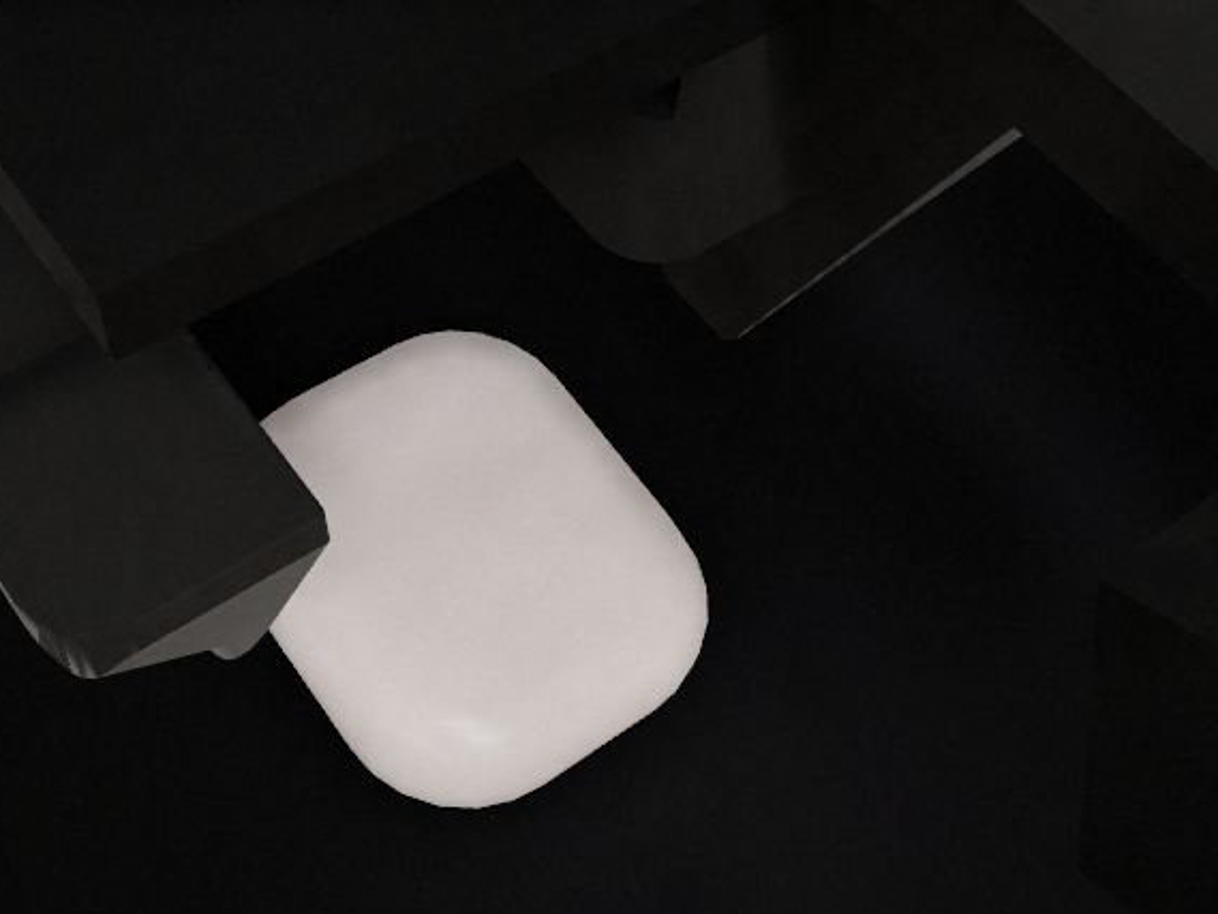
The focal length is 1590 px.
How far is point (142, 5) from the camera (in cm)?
9.0
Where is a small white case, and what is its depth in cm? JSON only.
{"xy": [474, 604], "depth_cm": 19.4}
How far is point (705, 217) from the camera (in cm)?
11.5
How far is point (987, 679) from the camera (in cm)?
21.9
